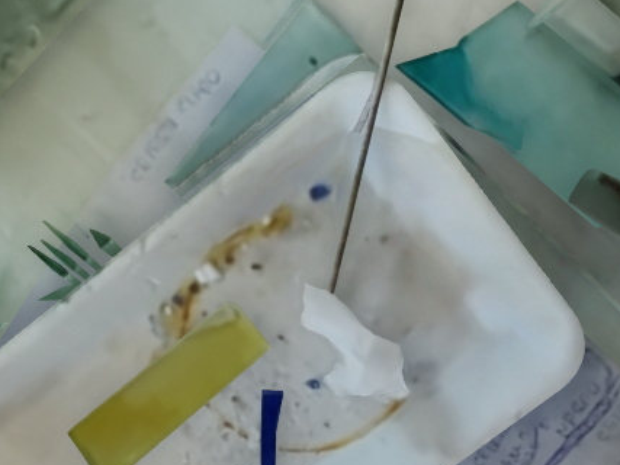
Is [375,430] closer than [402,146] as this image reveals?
No

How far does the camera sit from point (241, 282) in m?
0.172

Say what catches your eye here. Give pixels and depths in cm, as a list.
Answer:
- yellow strip [234,342]: 17.0 cm
- skewer [336,273]: 17.0 cm
- white tissue [328,318]: 17.1 cm

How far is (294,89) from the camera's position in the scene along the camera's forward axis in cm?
16.6

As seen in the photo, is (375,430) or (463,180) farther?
(375,430)

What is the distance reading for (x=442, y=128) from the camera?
0.174m

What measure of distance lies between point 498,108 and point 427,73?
3.4cm

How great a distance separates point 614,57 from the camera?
16.4 cm

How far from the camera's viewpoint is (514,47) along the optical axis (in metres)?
0.174

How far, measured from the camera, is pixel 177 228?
0.154m

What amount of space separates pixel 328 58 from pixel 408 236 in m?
0.081

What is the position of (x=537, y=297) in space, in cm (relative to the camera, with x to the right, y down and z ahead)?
(8.9, 2.5, 16.9)

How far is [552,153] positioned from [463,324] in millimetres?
83

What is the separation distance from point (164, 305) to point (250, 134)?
3.23 inches

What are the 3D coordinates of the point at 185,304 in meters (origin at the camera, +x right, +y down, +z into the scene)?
(-0.054, 0.031, 0.171)

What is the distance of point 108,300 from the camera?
160mm

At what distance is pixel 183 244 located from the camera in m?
0.162
